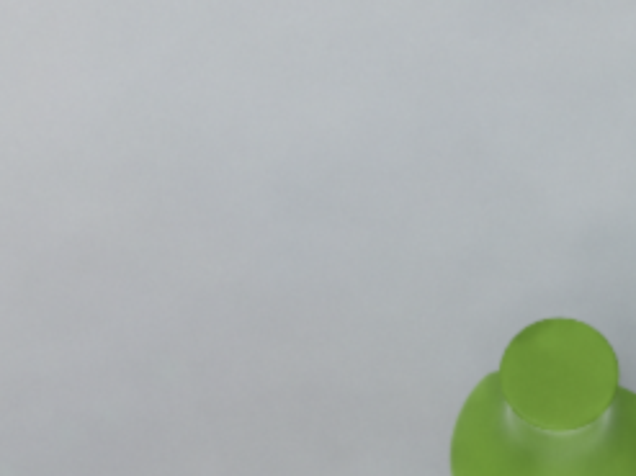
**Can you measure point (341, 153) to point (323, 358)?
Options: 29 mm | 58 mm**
58 mm

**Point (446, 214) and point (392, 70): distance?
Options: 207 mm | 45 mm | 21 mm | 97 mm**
45 mm

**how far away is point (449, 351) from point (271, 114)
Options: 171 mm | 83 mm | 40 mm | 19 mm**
83 mm

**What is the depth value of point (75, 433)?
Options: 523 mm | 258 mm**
523 mm

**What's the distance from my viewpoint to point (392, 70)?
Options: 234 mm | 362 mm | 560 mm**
560 mm

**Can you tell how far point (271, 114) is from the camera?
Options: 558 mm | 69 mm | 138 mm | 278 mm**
558 mm

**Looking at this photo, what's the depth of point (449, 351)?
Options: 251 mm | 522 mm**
522 mm

